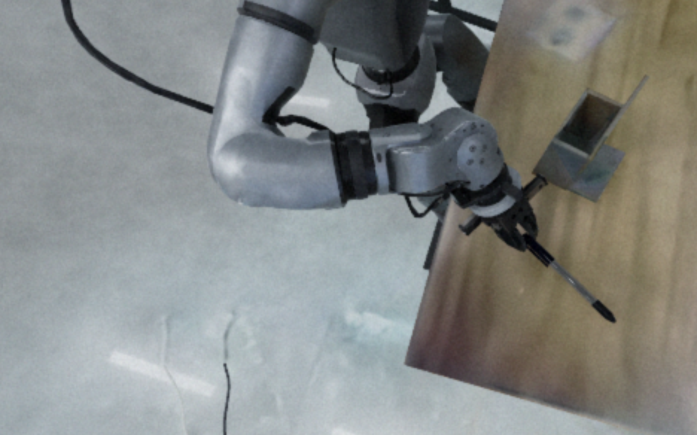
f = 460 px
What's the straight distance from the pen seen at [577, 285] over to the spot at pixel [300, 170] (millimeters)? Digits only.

336

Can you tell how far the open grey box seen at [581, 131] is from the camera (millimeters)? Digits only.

567

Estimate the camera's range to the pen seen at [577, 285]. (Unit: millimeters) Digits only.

487

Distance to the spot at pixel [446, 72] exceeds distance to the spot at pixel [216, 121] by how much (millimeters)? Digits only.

420

